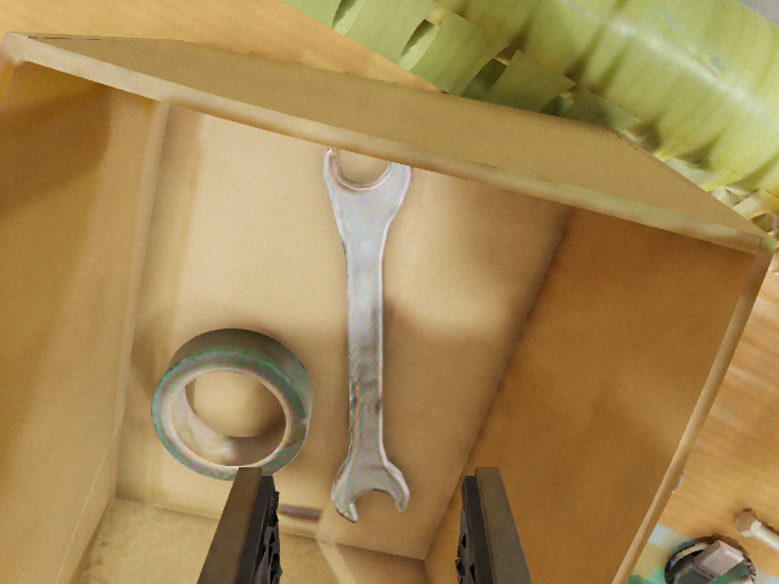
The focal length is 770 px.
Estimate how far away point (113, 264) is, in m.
0.217
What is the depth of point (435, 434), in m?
0.271
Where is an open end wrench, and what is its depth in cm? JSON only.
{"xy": [360, 225], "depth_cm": 23.3}
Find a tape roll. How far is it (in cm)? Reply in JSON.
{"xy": [168, 419], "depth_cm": 25.0}
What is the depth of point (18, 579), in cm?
20.4
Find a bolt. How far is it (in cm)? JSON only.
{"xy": [751, 523], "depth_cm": 30.4}
